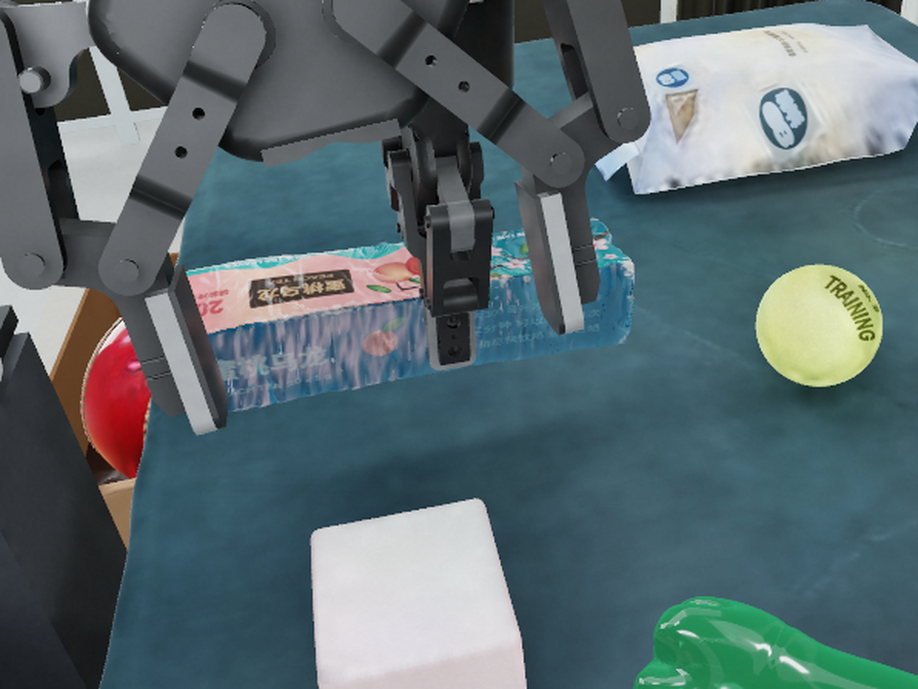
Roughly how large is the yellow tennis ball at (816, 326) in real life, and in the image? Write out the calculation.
Physical span: about 6.5 cm
Edges: (756, 326), (882, 326)
Span in pixels = 882 - 756 = 126 px
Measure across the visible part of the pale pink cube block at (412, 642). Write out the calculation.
Physical span: about 7.0 cm
Edges: (317, 666), (515, 618)
Span in pixels = sqrt((515 - 317)^2 + (666 - 618)^2) = 204 px
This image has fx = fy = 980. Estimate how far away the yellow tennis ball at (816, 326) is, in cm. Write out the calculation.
Distance = focal length * physical span / span in pixels = 980 * 6.5 / 126 = 50.6 cm
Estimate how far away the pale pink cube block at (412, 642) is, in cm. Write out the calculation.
Distance = focal length * physical span / span in pixels = 980 * 7.0 / 204 = 33.6 cm
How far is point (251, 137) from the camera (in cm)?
21.3
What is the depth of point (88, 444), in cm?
126.7
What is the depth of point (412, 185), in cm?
42.0
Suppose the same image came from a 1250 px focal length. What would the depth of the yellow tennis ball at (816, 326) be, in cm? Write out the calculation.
Distance = focal length * physical span / span in pixels = 1250 * 6.5 / 126 = 64.5 cm
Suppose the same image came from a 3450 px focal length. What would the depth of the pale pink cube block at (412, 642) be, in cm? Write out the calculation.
Distance = focal length * physical span / span in pixels = 3450 * 7.0 / 204 = 118.4 cm
